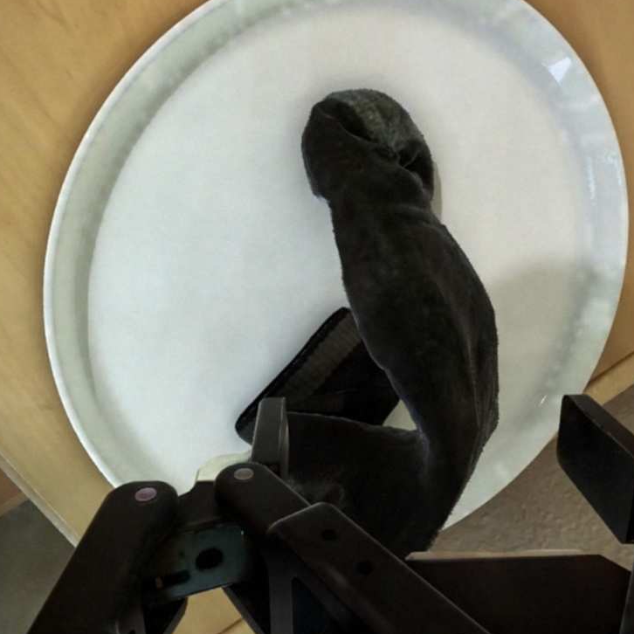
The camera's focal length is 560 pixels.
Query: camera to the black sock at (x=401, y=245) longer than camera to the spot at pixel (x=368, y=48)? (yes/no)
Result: No.
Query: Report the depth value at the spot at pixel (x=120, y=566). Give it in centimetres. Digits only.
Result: 9.0
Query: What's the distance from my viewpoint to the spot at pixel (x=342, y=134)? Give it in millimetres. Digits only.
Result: 183
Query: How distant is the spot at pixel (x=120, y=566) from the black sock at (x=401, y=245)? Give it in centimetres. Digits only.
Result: 12.2
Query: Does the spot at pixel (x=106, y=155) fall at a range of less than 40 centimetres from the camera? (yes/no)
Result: Yes.
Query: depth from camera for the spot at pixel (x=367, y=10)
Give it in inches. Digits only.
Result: 8.4
